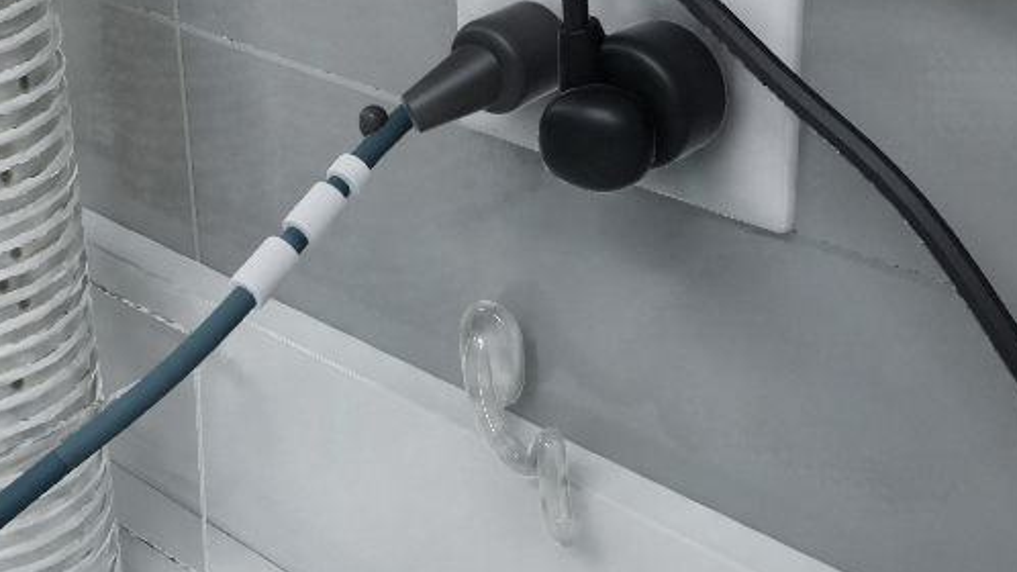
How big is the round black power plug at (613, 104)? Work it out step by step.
Real size ≈ 4.7 cm
Opposite edges: (547, 102), (726, 108)
Apparent size = √((726 - 547)² + (108 - 102)²) = 179 px
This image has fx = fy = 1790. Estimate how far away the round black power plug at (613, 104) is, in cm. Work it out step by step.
Distance = focal length × real size / apparent size = 1790 × 4.7 / 179 = 47.0 cm
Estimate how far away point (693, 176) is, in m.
0.49
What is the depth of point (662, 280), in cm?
51.8
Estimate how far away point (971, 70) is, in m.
0.43
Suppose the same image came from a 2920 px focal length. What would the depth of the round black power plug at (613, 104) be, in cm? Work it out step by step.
Distance = focal length × real size / apparent size = 2920 × 4.7 / 179 = 76.7 cm
